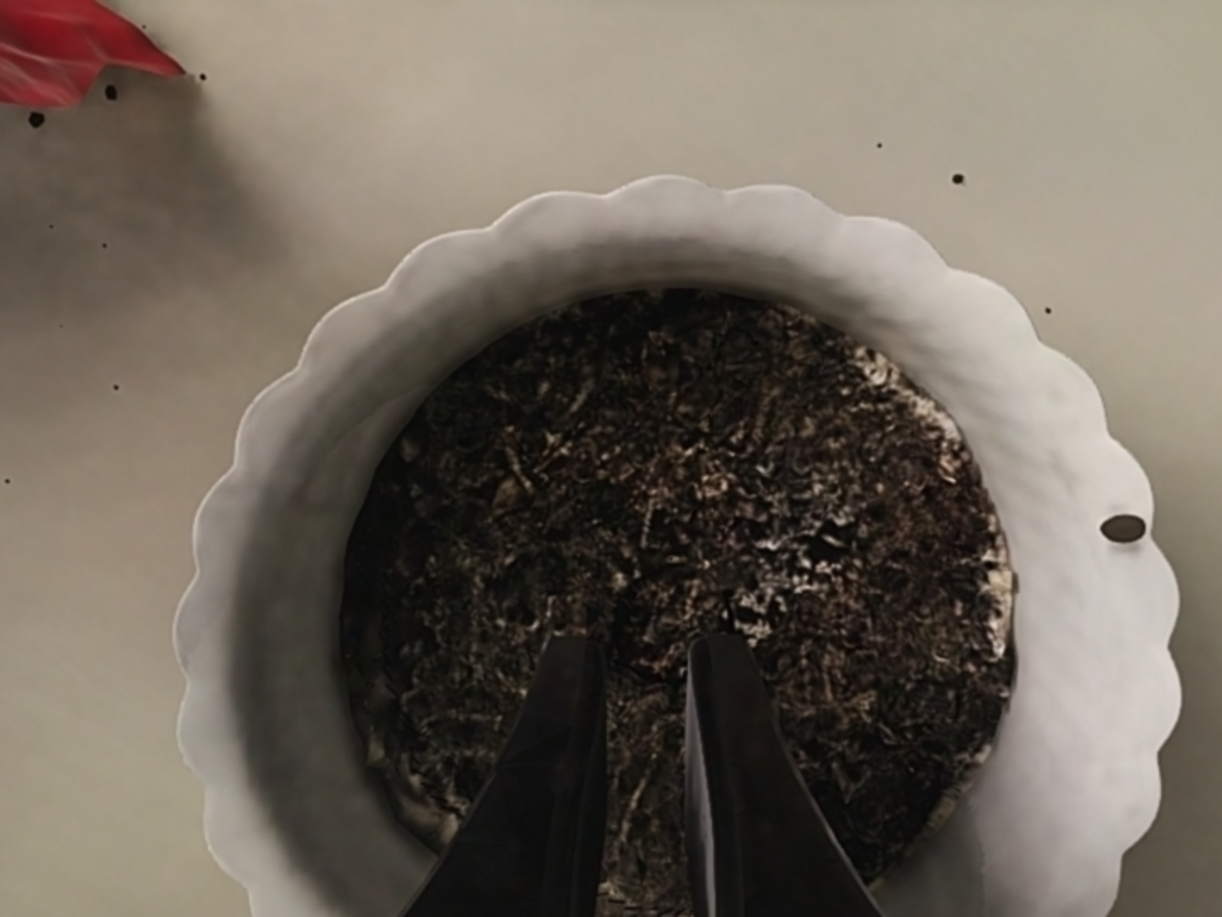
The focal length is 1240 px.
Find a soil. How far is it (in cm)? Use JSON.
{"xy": [790, 448], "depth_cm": 18.0}
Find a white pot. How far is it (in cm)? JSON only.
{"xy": [1060, 516], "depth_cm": 16.1}
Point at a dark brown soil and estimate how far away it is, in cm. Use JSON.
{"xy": [572, 329], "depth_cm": 17.8}
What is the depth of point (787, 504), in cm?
18.2
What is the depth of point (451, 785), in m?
0.18
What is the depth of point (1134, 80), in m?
0.23
